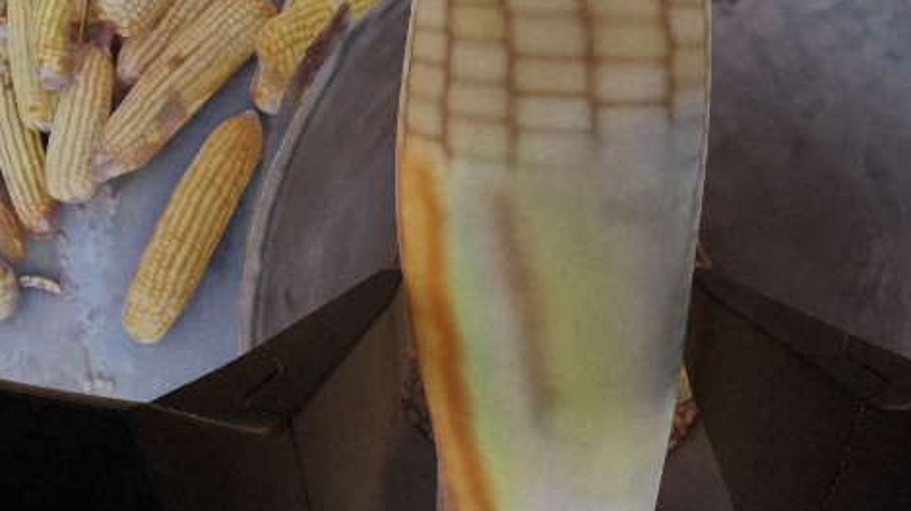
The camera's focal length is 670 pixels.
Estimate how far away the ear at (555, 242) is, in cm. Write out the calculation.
Physical size ≈ 4.2 cm
Opposite edges: (397, 231), (695, 253)
Size in the image = √((695 - 397)² + (253 - 231)²) = 299 px
Depth = focal length · physical size / size in the image = 670 · 4.2 / 299 = 9.4 cm
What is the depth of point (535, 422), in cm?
9.0
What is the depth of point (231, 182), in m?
0.494
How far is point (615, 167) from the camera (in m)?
0.079
